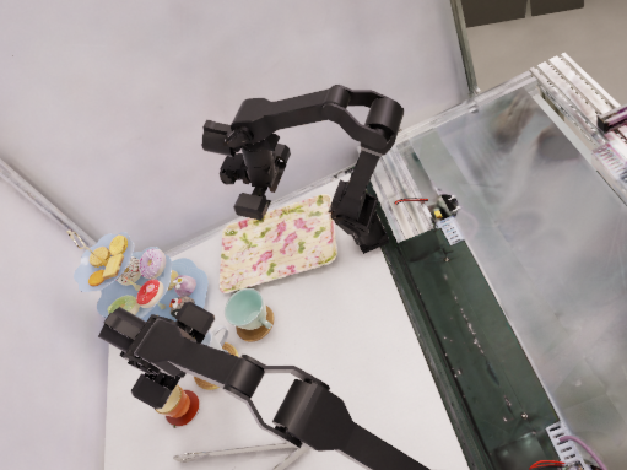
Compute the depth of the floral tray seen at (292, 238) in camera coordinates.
1.32 meters.
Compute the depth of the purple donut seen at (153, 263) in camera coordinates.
1.25 meters.
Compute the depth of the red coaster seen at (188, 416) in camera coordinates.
1.13 meters.
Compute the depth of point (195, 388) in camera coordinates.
1.17 meters.
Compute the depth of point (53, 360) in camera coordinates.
1.17 meters.
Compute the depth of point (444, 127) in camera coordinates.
1.35 meters.
